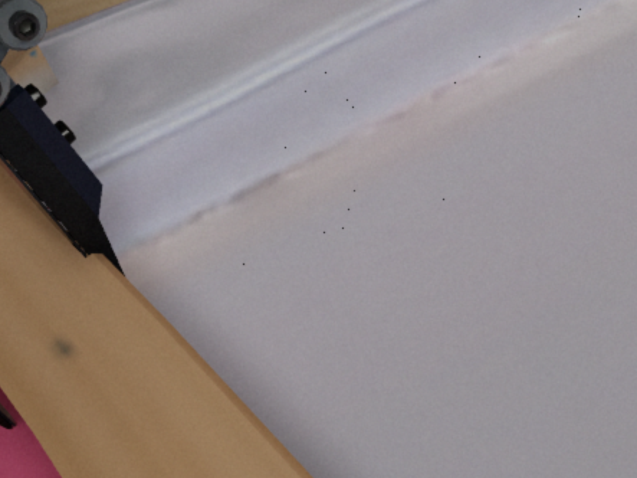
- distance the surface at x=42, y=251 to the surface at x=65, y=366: 33 millimetres
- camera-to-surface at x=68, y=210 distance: 237 millimetres
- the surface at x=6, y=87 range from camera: 220 millimetres
